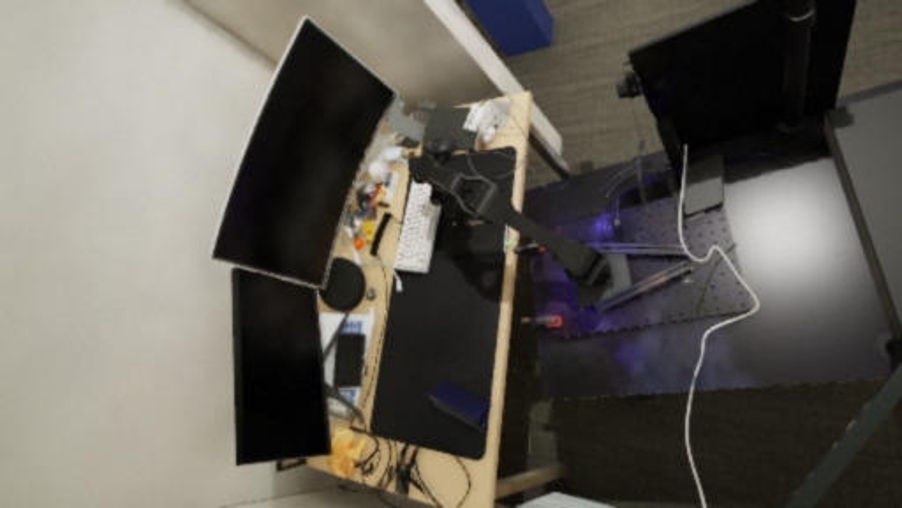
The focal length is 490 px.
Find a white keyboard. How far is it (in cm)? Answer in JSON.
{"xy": [427, 223], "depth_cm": 155.2}
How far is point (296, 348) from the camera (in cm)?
145.7
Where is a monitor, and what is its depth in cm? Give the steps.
Location: (263, 350)
Endpoints: (294, 284), (299, 458)
Apparent size = √((299 − 294)² + (458 − 284)²) = 174 px
Physical size ≈ 51.0 cm
Depth = focal length × physical size ÷ apparent size = 490 × 51.0 ÷ 174 = 143.6 cm
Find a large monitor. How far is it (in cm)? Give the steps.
Location: (270, 196)
Endpoints: (257, 271), (357, 58)
Apparent size = √((357 − 257)² + (271 − 58)²) = 235 px
Physical size ≈ 71.7 cm
Depth = focal length × physical size ÷ apparent size = 490 × 71.7 ÷ 235 = 149.5 cm
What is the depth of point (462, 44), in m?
1.54
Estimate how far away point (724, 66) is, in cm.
93.3
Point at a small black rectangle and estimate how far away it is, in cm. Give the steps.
Location: (344, 355)
Endpoints: (347, 387), (351, 333)
Apparent size = √((351 − 347)² + (387 − 333)²) = 54 px
Physical size ≈ 16.7 cm
Depth = focal length × physical size ÷ apparent size = 490 × 16.7 ÷ 54 = 151.5 cm
